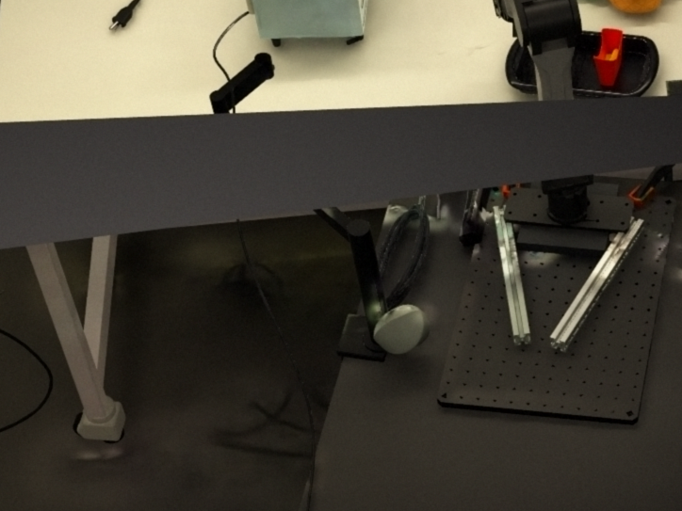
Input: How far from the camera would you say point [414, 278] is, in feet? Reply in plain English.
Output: From the lens, point [414, 278] is about 11.7 ft away.
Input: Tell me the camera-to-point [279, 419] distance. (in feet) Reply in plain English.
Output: From where the picture was taken, point [279, 419] is about 14.5 ft away.
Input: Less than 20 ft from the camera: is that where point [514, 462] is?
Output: yes
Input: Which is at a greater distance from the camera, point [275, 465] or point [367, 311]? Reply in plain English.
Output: Measured from the camera, the farther of point [275, 465] and point [367, 311] is point [275, 465].
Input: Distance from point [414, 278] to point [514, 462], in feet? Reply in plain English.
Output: Between point [514, 462] and point [414, 278], the distance is 1.3 ft.
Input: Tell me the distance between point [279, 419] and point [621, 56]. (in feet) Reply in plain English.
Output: A straight line from point [279, 419] to point [621, 56] would be 3.5 ft long.
